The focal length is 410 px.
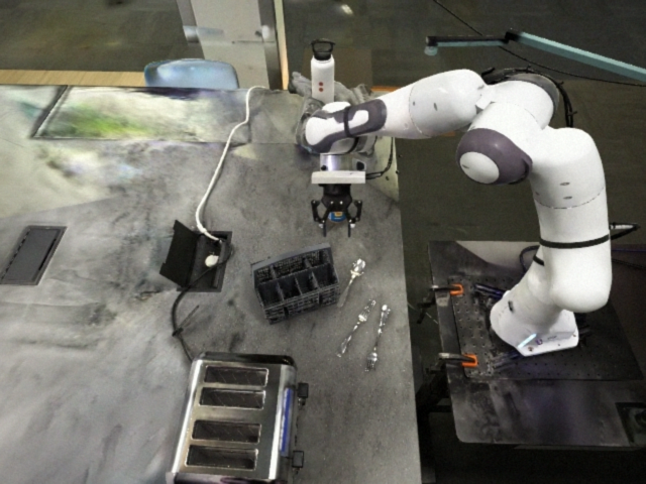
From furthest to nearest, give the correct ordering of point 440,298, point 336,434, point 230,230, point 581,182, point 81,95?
1. point 81,95
2. point 230,230
3. point 440,298
4. point 336,434
5. point 581,182

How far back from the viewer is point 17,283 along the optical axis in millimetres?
1250

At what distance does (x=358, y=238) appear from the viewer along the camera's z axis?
1341mm

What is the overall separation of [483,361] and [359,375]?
13.06 inches

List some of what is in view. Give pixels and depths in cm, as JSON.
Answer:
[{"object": "black outlet box", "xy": [185, 235], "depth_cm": 130.9}, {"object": "white water bottle", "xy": [326, 73], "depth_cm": 158.3}, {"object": "dark grey cutlery basket", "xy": [295, 285], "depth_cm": 118.2}]

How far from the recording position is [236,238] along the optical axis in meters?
1.346

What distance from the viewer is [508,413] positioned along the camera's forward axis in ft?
3.350

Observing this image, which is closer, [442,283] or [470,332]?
[470,332]

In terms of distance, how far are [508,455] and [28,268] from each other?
79.89 inches

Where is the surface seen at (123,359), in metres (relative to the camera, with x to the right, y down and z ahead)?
(-0.543, 0.320, 1.115)

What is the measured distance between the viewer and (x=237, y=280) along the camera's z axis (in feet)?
4.114

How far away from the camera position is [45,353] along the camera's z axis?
1.127 meters

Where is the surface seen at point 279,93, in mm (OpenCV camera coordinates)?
(-193, -656, 1804)

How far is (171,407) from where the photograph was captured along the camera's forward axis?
1042 mm

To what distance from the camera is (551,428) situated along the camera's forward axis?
3.283 ft

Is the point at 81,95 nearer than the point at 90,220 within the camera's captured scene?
No

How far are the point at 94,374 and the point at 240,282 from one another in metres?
0.454

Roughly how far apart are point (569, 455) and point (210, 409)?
5.762 ft
